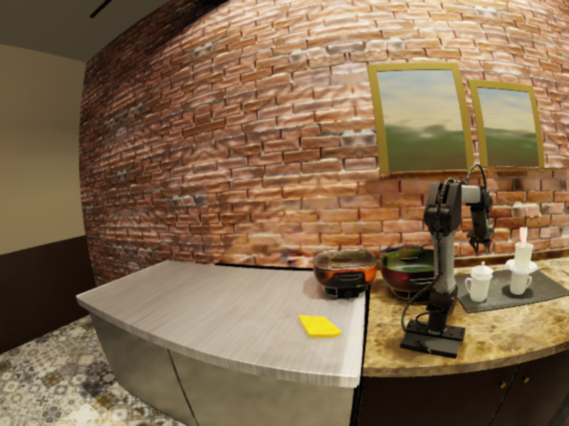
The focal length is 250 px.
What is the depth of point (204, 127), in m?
1.597
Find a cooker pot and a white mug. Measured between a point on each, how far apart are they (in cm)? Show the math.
Cooker pot: pixel (352, 287), depth ≈ 104.9 cm
White mug: pixel (480, 294), depth ≈ 74.5 cm
Offset in the image plane ≈ 46.8 cm
Depth offset = 104.9 - 74.5 = 30.4 cm
Straight-line distance = √(offset in the image plane² + depth offset²) = √(46.8² + 30.4²) = 55.8 cm
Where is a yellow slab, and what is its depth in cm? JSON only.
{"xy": [308, 322], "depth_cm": 86.1}
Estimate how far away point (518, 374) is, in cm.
44.4
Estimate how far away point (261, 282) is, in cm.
134.2
